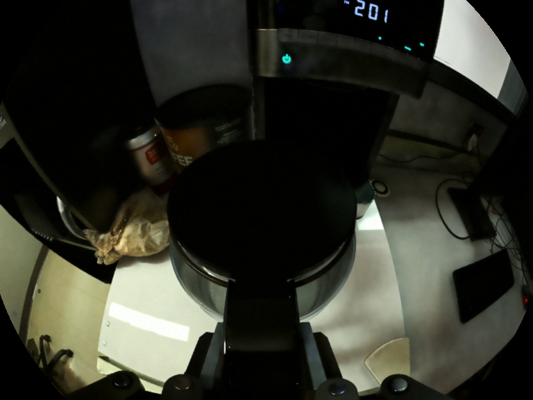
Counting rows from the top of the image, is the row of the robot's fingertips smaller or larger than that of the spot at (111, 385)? Smaller.
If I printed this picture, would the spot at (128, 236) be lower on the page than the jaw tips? No.
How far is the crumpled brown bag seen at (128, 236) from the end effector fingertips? Approx. 0.265 m.
